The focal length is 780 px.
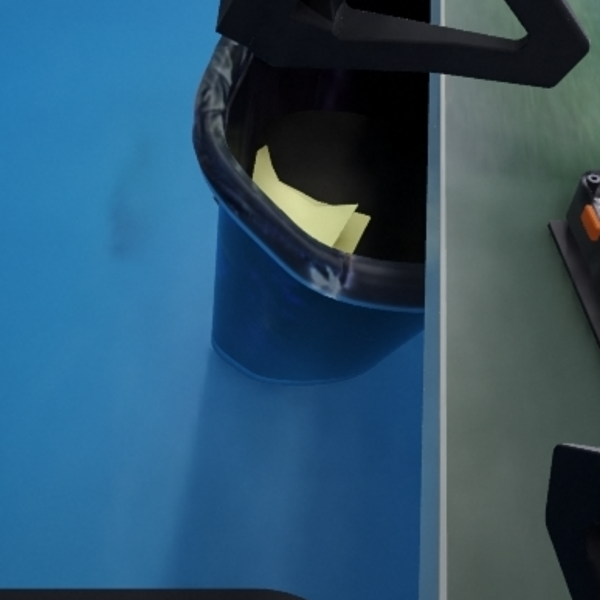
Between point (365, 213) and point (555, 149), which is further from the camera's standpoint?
point (365, 213)

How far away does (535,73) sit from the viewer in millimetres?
207

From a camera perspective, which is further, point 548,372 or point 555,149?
point 555,149

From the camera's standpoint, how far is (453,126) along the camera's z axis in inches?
13.21

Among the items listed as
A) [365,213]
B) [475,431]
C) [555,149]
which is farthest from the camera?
[365,213]

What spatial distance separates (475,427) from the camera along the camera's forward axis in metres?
0.232

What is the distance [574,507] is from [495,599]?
0.092 m

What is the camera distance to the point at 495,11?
0.405m

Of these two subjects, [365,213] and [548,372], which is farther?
[365,213]

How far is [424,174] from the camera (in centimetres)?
106.1

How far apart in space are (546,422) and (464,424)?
2.4cm

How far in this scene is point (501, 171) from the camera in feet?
1.037

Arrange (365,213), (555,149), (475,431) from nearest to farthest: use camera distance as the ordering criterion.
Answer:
(475,431) < (555,149) < (365,213)

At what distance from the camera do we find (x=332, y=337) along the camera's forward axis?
786mm

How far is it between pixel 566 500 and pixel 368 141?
40.15 inches

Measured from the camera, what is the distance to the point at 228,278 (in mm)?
847

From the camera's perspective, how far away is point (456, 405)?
0.777ft

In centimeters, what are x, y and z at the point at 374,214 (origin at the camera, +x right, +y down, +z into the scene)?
(9.4, -10.8, 100.1)

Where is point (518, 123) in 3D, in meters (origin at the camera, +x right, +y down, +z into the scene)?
(0.092, -0.074, 0.339)

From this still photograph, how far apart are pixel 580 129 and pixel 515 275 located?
3.84 inches

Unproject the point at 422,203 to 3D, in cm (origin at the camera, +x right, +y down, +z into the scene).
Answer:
(15.7, -12.3, 102.0)

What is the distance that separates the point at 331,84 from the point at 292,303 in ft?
1.719
